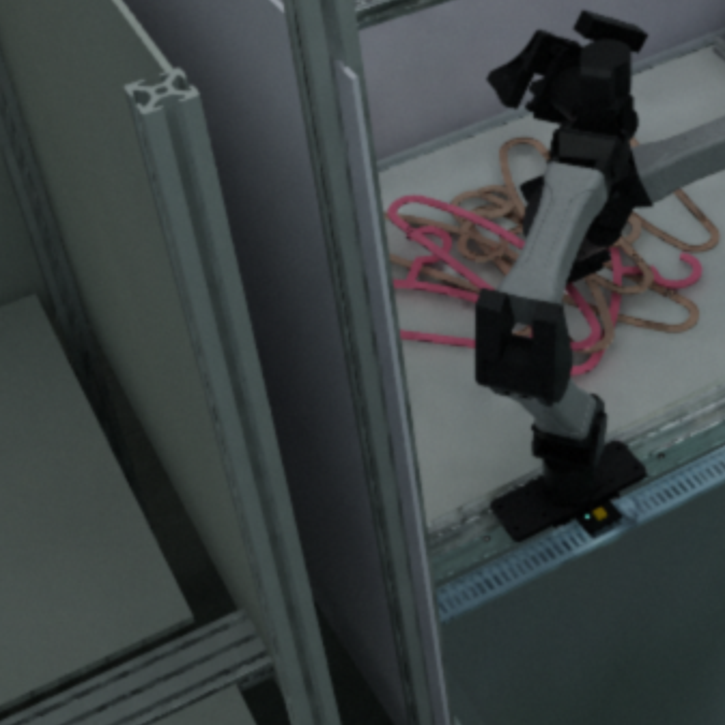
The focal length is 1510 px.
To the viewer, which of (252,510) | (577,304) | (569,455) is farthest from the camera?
(577,304)

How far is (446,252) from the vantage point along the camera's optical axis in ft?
7.219

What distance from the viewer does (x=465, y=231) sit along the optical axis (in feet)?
7.595

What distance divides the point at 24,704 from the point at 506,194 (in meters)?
1.248

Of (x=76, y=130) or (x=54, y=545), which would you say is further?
(x=54, y=545)

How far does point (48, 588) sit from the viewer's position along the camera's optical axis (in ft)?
6.341

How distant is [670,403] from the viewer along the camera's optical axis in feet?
6.648

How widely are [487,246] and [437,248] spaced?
0.111m

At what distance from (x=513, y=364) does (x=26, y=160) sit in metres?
0.916

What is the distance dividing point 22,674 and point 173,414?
0.358 metres

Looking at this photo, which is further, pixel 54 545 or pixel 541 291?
pixel 54 545

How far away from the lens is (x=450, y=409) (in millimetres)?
2068

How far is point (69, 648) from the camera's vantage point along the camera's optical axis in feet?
6.110

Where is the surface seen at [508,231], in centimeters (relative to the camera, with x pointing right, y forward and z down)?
(22.4, 229.5, -20.1)

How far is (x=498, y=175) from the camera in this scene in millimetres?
2431

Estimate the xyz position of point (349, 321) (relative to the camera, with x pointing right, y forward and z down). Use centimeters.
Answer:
(-1.0, 123.2, -3.4)

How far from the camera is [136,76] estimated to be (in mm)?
1171
